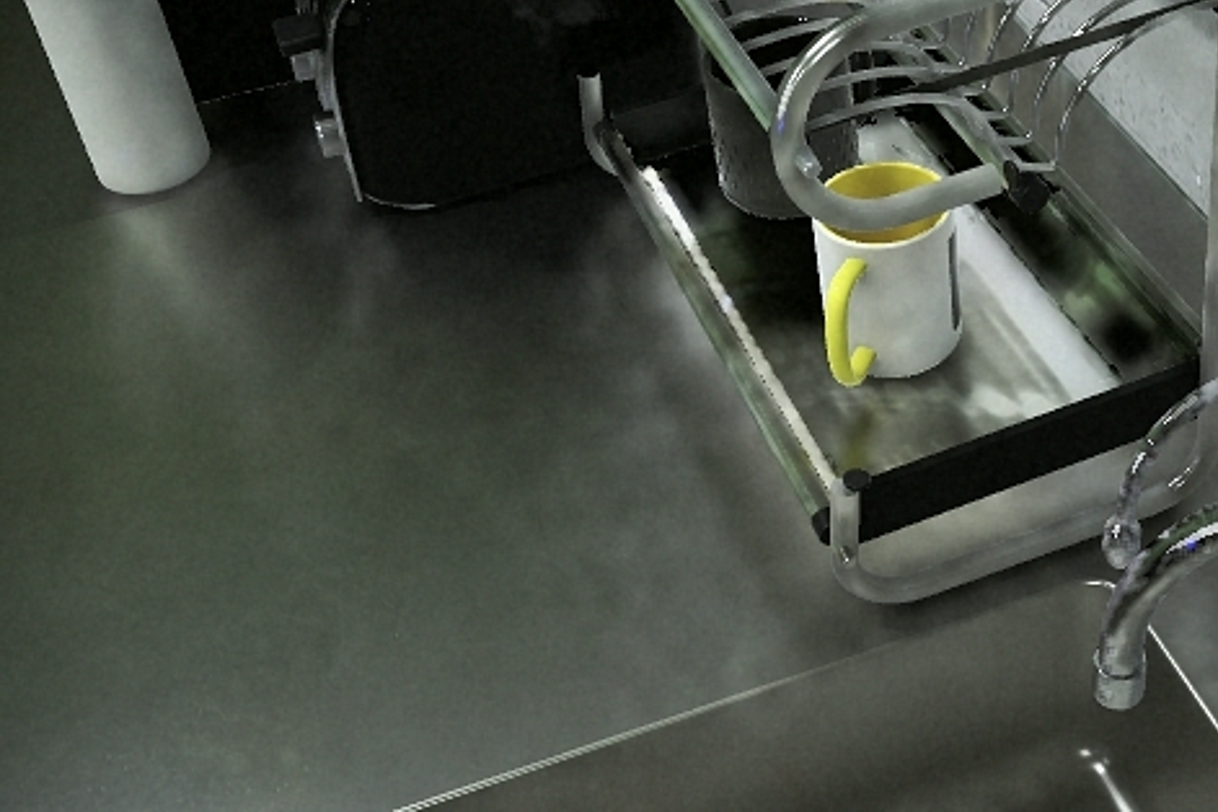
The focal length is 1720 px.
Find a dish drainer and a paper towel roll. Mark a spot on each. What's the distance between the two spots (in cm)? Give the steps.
Dish drainer: at (960, 435), depth: about 99.4 cm
Paper towel roll: at (115, 109), depth: about 126.4 cm
Gap across the image: about 64.0 cm
Depth gap = 126.4 - 99.4 = 27.0 cm
Distance = sqrt(gap across the image^2 + depth gap^2) = sqrt(64.0^2 + 27.0^2) = 69.5 cm
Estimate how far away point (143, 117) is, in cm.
127.5
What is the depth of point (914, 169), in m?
1.02
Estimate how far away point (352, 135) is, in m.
1.23
